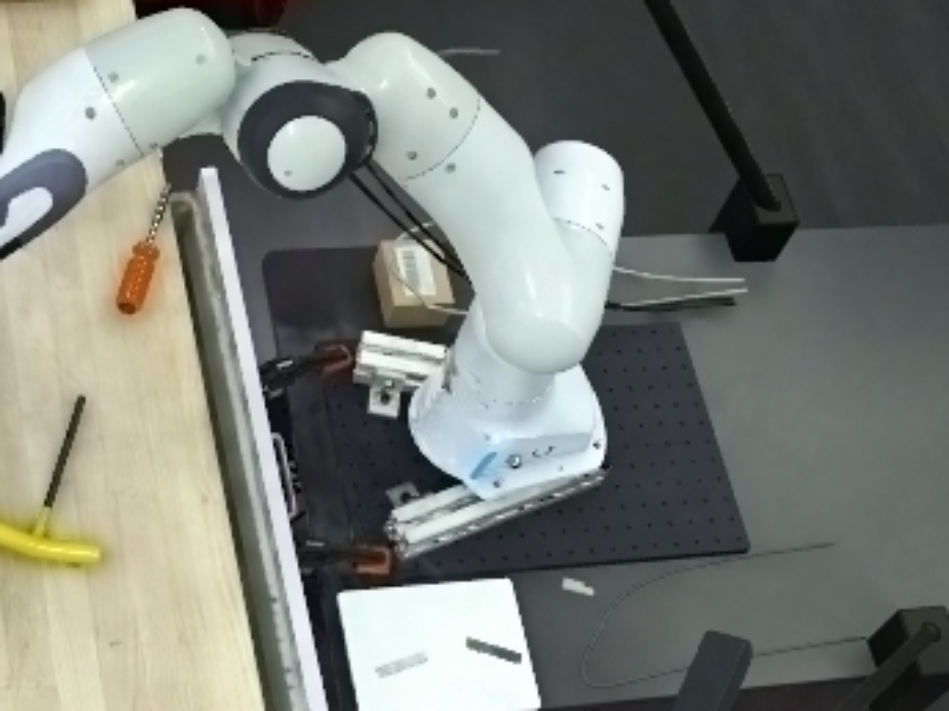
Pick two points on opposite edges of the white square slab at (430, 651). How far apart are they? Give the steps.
Physical size ≈ 19.8 cm
Edge pixels: (347, 660), (526, 642)
Size in the image = √((526 − 347)² + (660 − 642)²) = 180 px
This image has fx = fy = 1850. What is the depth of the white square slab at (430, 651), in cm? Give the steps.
Depth = focal length × physical size ÷ size in the image = 1850 × 19.8 ÷ 180 = 203.5 cm
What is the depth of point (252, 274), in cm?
308.6
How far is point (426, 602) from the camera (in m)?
1.997
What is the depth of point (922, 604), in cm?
211.1
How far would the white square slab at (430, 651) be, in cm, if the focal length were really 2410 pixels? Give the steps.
Depth = focal length × physical size ÷ size in the image = 2410 × 19.8 ÷ 180 = 265.1 cm
